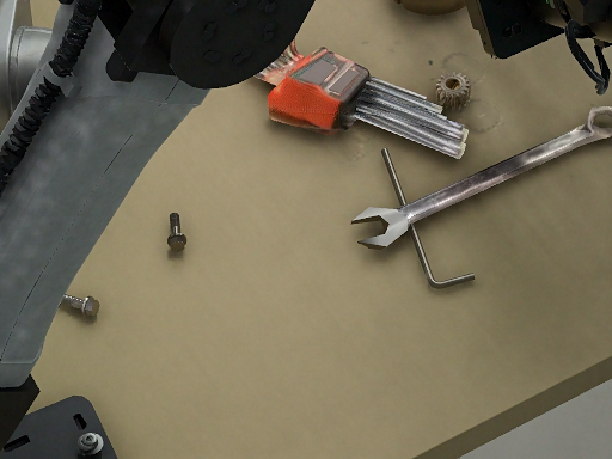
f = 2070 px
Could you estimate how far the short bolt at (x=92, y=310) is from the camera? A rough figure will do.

~1.15m

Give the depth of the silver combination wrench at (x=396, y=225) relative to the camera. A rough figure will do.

~1.17m

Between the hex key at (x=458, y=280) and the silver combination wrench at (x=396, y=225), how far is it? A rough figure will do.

~0.05m

